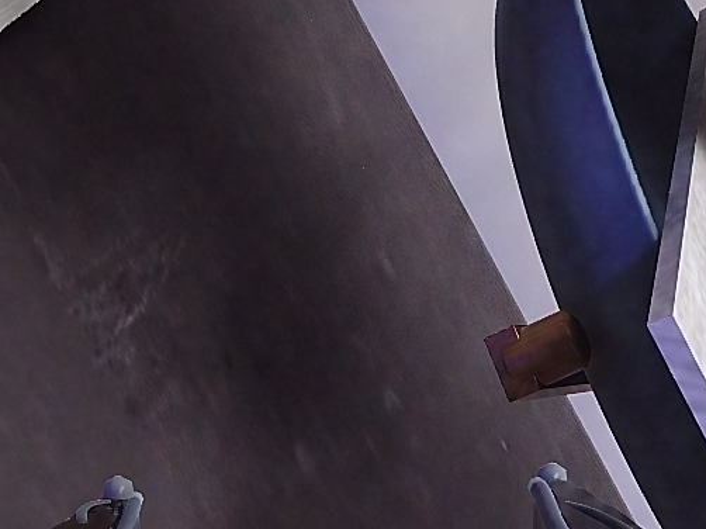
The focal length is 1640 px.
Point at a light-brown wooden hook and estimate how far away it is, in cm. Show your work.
Location: (523, 353)
Opposite edges: (498, 374), (590, 346)
Apparent span = √((590 - 498)² + (374 - 346)²) = 96 px
Real span ≈ 1.6 cm
Depth = focal length × real span / apparent span = 1640 × 1.6 / 96 = 27.3 cm
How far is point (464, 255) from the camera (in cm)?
67.1
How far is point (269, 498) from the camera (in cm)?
43.2
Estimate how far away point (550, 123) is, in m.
0.282
